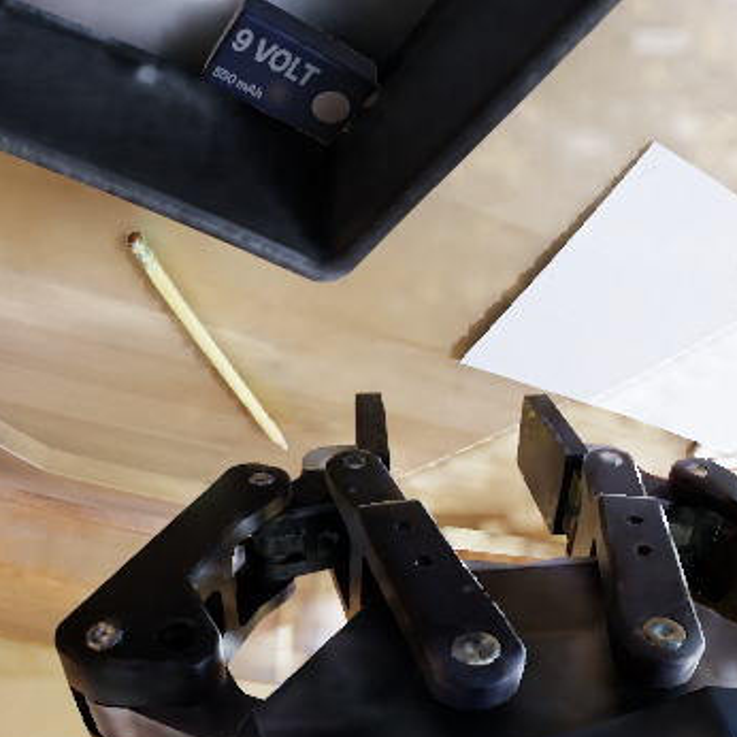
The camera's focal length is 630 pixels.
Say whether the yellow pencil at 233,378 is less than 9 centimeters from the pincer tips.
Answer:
nope
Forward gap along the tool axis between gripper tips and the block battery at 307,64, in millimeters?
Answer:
About 24 millimeters.
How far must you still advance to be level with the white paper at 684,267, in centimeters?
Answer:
Still 8.3 centimeters.
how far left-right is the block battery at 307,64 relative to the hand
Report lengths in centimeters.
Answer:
4.0 centimeters to the left or so.
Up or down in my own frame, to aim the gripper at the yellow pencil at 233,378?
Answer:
The gripper should go down.
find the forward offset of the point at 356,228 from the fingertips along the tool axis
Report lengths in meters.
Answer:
About 0.022 meters.
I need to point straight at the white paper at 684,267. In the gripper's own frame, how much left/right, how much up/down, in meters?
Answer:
Shift 0.114 meters to the right and 0.033 meters up.
